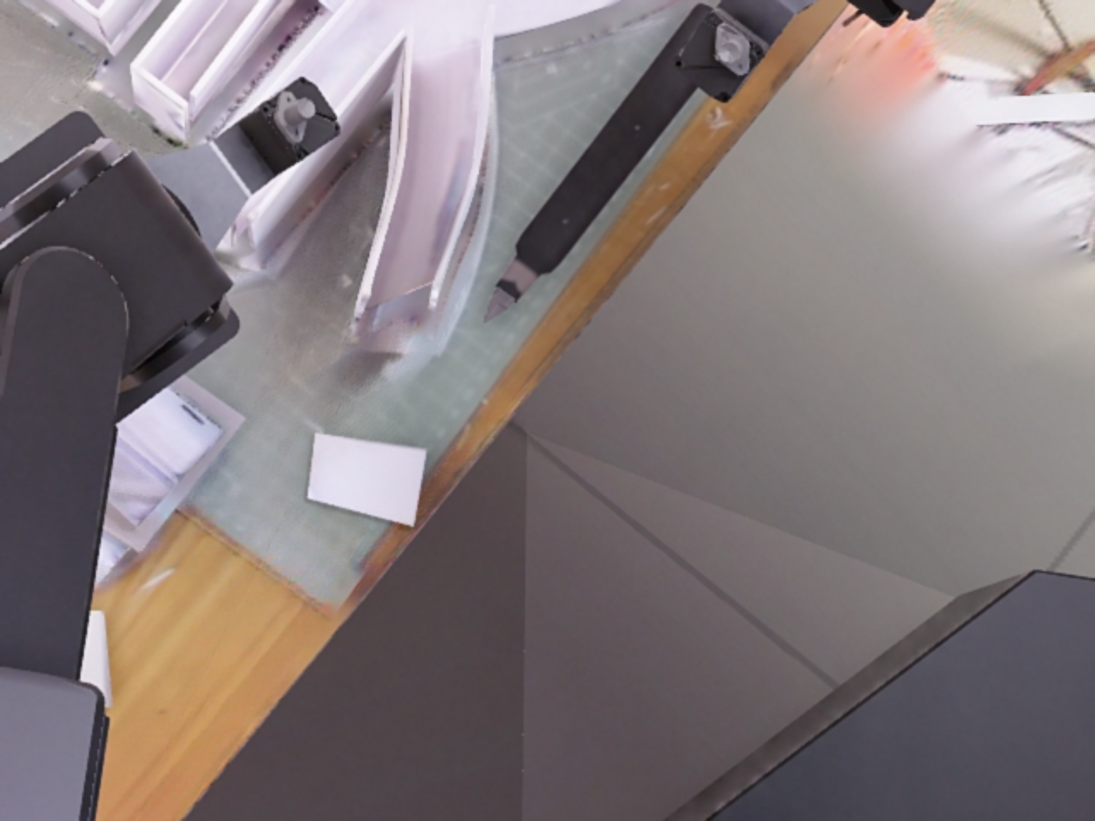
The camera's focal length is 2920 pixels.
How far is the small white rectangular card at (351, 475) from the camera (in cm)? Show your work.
Physical size ≈ 4.7 cm
Edges: (311, 469), (420, 487)
Apparent size = √((420 − 311)² + (487 − 469)²) = 110 px
Depth = focal length × physical size ÷ apparent size = 2920 × 4.7 ÷ 110 = 124.8 cm
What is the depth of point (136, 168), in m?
0.983
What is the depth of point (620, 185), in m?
1.271
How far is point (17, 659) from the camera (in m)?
0.877
